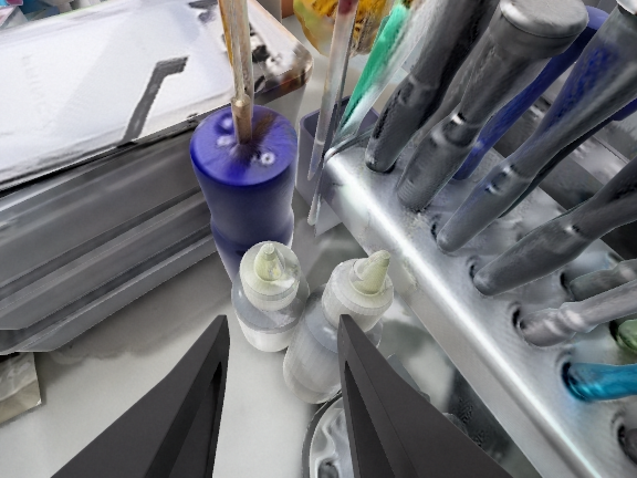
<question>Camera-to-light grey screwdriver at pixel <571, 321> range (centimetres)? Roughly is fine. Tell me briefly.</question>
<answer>The depth is 10 cm.</answer>
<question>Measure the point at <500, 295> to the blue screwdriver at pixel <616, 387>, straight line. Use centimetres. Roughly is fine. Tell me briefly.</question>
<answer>approx 4 cm</answer>
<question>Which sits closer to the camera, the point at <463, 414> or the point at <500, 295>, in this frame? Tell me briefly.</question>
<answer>The point at <500, 295> sits closer.</answer>
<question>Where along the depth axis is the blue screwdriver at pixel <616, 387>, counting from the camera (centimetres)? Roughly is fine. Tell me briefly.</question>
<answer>Estimated at 10 cm.</answer>
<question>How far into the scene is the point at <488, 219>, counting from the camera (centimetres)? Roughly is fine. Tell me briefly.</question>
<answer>I'd say 11 cm.</answer>
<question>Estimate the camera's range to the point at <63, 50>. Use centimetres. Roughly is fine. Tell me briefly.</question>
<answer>12 cm or so.</answer>
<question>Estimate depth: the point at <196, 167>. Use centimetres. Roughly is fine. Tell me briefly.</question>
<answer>Roughly 10 cm.</answer>
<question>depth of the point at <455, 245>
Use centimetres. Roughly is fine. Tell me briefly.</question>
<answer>About 12 cm.</answer>
